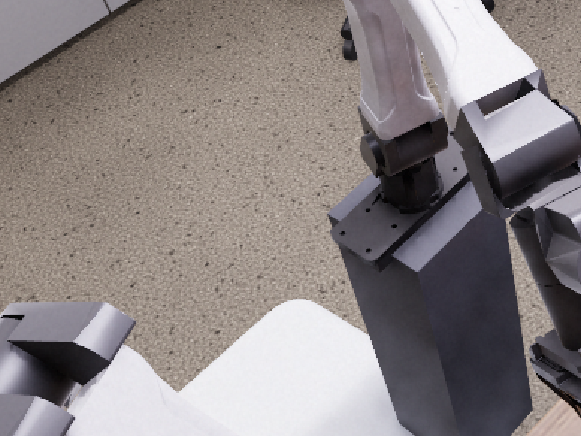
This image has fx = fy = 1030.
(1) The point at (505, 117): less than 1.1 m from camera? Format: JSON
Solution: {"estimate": true}
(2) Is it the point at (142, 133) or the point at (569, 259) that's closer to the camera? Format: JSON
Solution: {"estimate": "point at (569, 259)"}
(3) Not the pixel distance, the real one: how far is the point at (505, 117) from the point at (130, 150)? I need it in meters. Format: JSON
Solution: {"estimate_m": 2.00}
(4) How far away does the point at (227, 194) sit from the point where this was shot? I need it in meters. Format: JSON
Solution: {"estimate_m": 2.43}
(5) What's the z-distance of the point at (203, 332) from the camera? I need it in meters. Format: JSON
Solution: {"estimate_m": 2.20}
